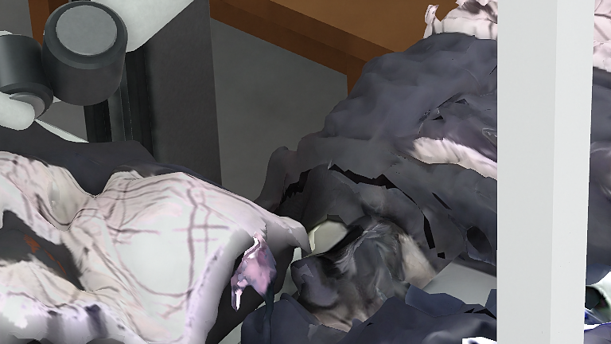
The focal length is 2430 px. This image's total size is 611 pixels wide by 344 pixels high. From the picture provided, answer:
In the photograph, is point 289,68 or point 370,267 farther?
point 289,68

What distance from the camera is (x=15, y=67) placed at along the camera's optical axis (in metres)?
1.850

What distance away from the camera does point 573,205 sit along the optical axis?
3.157 feet

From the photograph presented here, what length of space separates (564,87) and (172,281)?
3.120ft

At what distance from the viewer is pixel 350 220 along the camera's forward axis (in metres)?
2.027

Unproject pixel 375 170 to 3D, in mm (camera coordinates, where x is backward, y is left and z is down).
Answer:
(-2011, -58, -2)

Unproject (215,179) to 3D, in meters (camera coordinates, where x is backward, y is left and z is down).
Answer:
(-2.686, 0.100, 0.008)

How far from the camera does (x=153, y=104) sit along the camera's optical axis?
2.541 m

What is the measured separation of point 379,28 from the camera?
9.041ft

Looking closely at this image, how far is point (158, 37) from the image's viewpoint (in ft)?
8.195

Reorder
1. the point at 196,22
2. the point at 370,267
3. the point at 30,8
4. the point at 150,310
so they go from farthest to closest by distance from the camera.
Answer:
the point at 30,8, the point at 196,22, the point at 370,267, the point at 150,310

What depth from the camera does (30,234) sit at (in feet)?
6.066

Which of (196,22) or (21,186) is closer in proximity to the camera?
(21,186)

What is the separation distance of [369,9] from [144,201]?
3.110ft

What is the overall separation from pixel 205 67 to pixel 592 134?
0.745 m

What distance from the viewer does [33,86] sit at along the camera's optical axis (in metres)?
1.849

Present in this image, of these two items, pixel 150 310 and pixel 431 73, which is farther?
pixel 431 73

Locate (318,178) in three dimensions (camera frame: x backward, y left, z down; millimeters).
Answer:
(-2049, -11, 6)

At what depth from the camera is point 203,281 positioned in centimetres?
183.2

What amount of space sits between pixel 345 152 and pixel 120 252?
0.864 ft

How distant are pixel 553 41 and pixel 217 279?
96.1 cm

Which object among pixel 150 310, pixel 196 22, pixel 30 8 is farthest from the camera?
pixel 30 8

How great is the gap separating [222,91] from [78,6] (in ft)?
5.186
